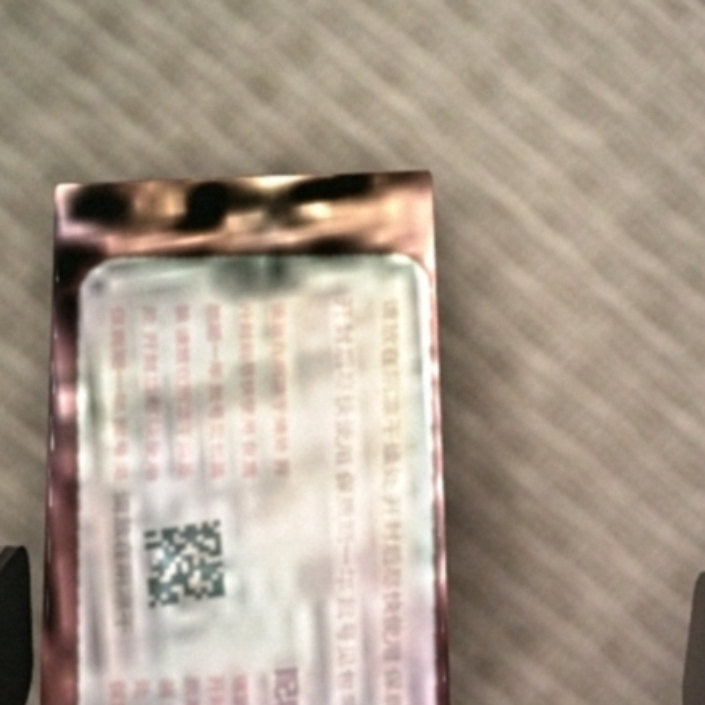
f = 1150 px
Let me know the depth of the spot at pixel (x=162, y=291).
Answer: That's 15.6 centimetres.
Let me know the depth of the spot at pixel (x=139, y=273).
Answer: That's 15.6 centimetres.
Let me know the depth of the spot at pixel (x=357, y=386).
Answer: That's 15.7 centimetres.
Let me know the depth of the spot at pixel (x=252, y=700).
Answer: That's 15.5 centimetres.
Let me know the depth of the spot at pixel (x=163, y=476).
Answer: That's 15.5 centimetres.
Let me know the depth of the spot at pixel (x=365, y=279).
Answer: That's 15.8 centimetres.
